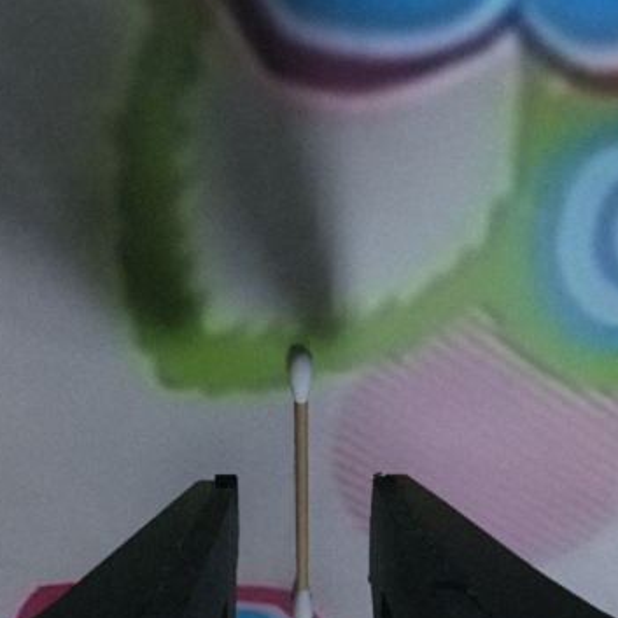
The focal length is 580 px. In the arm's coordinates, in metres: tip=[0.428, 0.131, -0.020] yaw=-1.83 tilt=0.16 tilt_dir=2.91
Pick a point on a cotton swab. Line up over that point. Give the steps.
Cotton swab: at (305, 606)
Spot straight below the gripper: (301, 408)
Gap right in the image ≈ 0.001 m
Gap up in the image ≈ -0.048 m
Image right, in the arm's axes = (cos(yaw), sin(yaw)) = (cos(-1.83), sin(-1.83)) = (-0.256, -0.967)
Image up, in the arm's axes = (-sin(yaw), cos(yaw)) = (0.967, -0.256)
Move = gap right · image right + gap up · image up = 0.001 · (-0.256, -0.967) + (-0.048) · (0.967, -0.256) = (-0.047, 0.011) m
New position = tip + move = (0.428, 0.131) + (-0.047, 0.011) = (0.381, 0.142) m
Distance to move = √((-0.047)² + 0.011²) = 0.048 m
Already lined up (within 0.02 m)? 0.048 ≥ 0.02, so no
